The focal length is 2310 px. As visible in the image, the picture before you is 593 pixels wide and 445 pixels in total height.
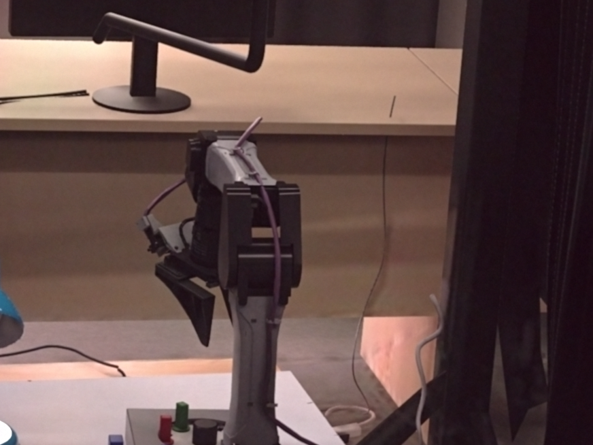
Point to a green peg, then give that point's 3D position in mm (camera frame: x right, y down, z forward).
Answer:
[181, 428], at (-156, 280, 3150)

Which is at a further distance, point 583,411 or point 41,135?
point 41,135

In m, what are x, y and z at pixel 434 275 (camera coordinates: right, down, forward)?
(0.288, 0.111, 4.811)

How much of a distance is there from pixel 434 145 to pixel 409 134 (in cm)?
9.3

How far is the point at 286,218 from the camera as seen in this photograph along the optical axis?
2.77m

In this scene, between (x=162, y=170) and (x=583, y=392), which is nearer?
(x=583, y=392)

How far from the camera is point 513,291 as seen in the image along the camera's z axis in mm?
4490

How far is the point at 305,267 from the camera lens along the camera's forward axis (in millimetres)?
4745

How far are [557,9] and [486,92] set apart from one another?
0.24 metres

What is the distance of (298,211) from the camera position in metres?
2.78

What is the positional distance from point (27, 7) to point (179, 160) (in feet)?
1.40

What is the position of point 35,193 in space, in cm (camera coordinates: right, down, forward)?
(-51.7, -5.7, 457.7)

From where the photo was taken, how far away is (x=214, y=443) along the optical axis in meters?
3.11

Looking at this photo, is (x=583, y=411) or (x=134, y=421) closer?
(x=134, y=421)

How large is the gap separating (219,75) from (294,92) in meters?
0.19

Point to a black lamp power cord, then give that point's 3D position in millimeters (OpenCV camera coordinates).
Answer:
(37, 348), at (-395, 192, 3517)

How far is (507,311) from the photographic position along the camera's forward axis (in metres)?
4.50

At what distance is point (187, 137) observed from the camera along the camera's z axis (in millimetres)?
4606

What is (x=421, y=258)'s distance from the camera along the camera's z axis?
15.727 feet
